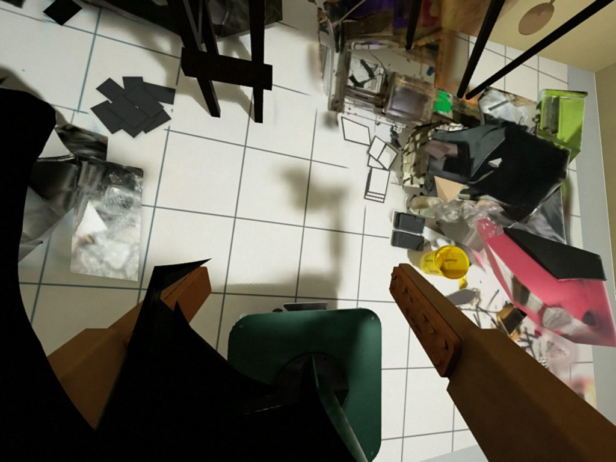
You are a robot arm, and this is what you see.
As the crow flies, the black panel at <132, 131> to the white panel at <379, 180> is 105.4 cm.
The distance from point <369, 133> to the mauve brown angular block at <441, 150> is 34.3 cm.
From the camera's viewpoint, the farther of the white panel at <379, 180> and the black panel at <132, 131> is the white panel.
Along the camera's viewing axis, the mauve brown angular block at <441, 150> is 81.4 cm out.
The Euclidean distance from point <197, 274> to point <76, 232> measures 89.6 cm.
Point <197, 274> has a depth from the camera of 7.3 cm.
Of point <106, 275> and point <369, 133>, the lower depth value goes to point <106, 275>.
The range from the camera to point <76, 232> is 63.6 cm.
